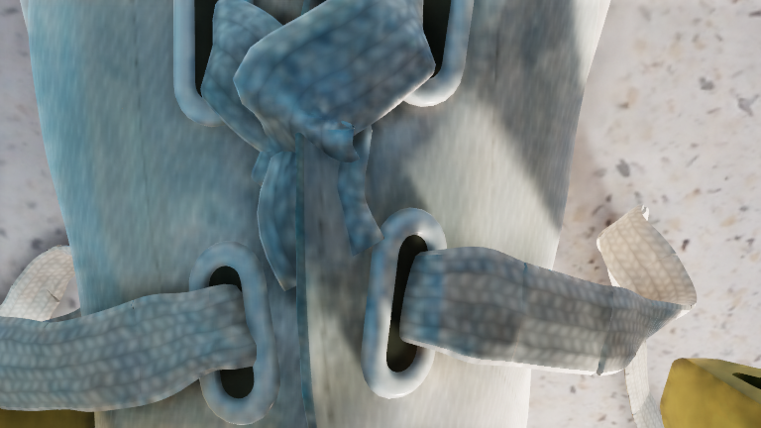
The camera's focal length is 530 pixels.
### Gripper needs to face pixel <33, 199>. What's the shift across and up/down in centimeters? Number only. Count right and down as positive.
-8.5, -1.3

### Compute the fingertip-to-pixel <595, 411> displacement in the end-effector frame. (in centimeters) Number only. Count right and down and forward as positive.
6.7, 5.8, 4.8

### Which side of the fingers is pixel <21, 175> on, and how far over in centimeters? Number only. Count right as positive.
-8.6

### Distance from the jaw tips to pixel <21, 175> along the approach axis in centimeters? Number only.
5.1

